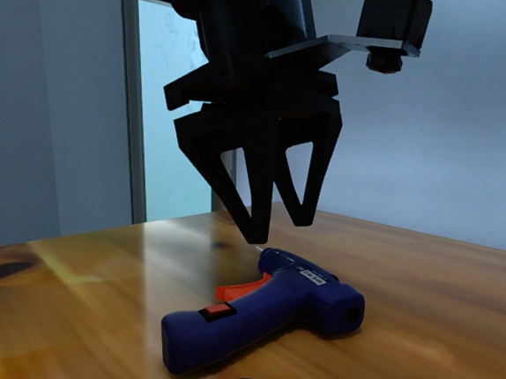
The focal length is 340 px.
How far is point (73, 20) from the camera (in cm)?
111.0
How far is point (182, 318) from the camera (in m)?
0.151
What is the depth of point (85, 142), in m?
1.170
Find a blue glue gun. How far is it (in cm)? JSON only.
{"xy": [290, 276], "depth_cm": 20.2}
